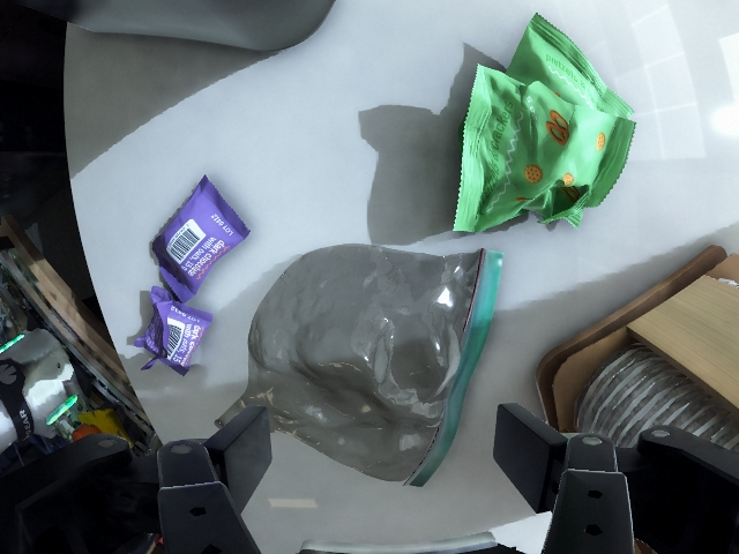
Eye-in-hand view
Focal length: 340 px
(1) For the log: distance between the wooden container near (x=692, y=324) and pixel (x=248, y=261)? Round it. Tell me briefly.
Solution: About 11 inches.
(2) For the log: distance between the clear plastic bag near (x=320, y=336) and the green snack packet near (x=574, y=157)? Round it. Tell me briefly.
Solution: About 6 inches.
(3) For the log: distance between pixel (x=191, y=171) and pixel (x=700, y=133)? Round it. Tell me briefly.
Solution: About 15 inches.
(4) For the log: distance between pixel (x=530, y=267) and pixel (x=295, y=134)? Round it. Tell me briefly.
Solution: About 7 inches.
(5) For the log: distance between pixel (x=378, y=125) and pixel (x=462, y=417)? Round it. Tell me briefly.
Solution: About 8 inches.
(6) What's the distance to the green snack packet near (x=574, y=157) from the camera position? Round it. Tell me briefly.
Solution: I'd say 5 inches.
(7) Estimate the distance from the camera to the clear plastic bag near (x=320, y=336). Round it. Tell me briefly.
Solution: It's 7 inches away.
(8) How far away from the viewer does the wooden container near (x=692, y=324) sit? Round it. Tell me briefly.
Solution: Close to 5 inches.
